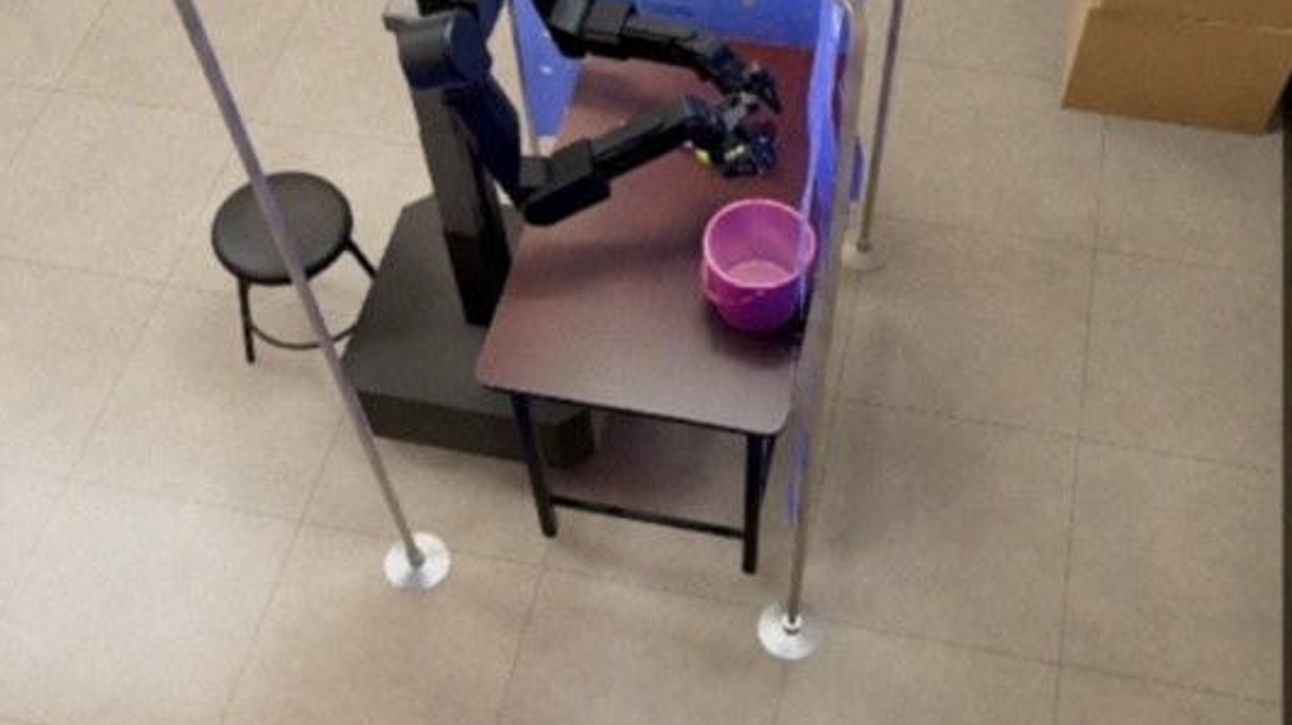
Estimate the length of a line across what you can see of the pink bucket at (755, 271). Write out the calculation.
Physical span ≈ 24.7 cm
Edge pixels: (750, 200), (750, 330)
Span in the image = 330 - 200 = 130 px
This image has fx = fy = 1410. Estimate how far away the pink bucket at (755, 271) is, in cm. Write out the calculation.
Depth = focal length * physical span / span in the image = 1410 * 24.7 / 130 = 267.9 cm
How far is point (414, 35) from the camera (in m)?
2.346
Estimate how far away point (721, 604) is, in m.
3.248
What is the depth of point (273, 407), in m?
3.541
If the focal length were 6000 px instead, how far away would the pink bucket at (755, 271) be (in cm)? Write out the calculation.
Depth = focal length * physical span / span in the image = 6000 * 24.7 / 130 = 1140.0 cm
